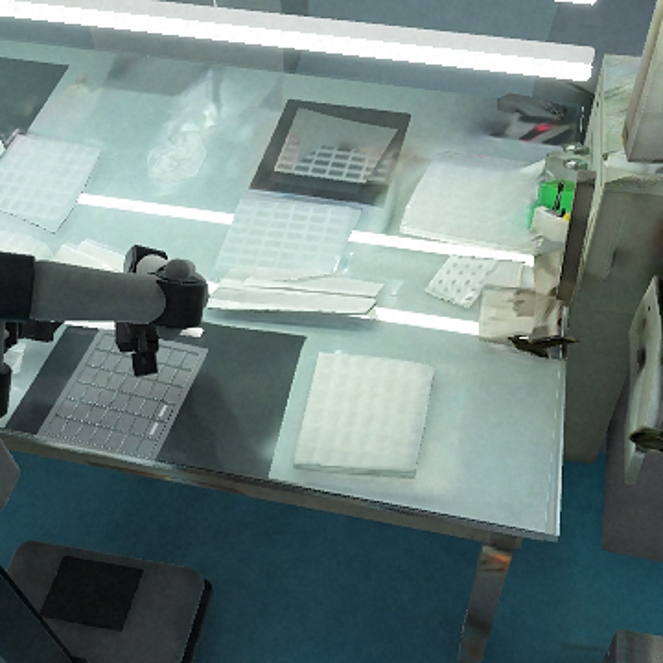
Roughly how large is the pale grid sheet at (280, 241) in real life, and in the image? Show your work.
True span ~ 26.4 cm
Edge pixels: (226, 236), (344, 248)
Span in the image = sqrt((344 - 226)**2 + (248 - 236)**2) = 119 px
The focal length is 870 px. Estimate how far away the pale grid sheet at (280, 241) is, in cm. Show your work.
Depth = focal length * true span / span in the image = 870 * 26.4 / 119 = 193.0 cm
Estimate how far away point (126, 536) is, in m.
2.305
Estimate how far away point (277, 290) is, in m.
1.808
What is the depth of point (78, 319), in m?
1.140
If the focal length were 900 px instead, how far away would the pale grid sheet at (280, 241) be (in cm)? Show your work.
Depth = focal length * true span / span in the image = 900 * 26.4 / 119 = 199.7 cm
